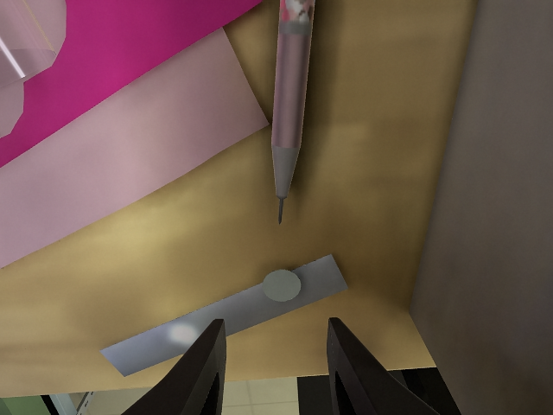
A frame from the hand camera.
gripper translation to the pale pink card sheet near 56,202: left: 8.2 centimetres, up: 2.9 centimetres, forward: 3.7 centimetres
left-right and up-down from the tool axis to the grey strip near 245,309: left: 1.3 centimetres, down: 2.2 centimetres
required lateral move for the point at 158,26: left
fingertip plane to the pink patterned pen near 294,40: 2.9 centimetres
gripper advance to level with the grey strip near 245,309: 3.6 centimetres
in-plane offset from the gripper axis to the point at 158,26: left: 3.5 centimetres, up: 8.7 centimetres
